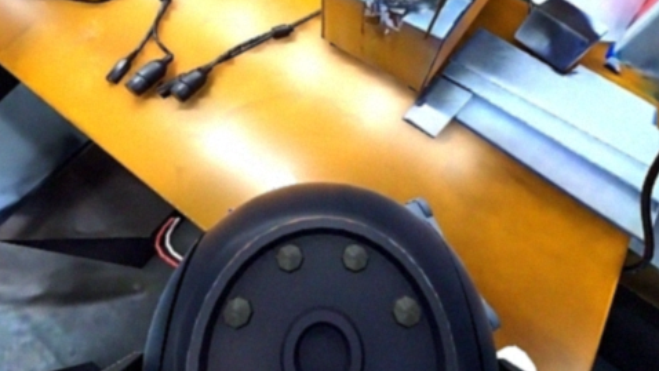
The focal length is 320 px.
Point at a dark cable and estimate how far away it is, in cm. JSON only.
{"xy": [133, 86], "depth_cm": 31.0}
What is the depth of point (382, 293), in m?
0.073
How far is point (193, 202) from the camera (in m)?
0.281
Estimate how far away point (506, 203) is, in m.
0.283
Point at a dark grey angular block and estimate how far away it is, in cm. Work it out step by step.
Pixel: (564, 25)
Endpoints: (531, 11), (587, 51)
Apparent span = √((587 − 531)² + (51 − 11)²) = 69 px
Real span ≈ 6.6 cm
Distance from the camera = focal length × real span / apparent span = 320 × 6.6 / 69 = 30.6 cm
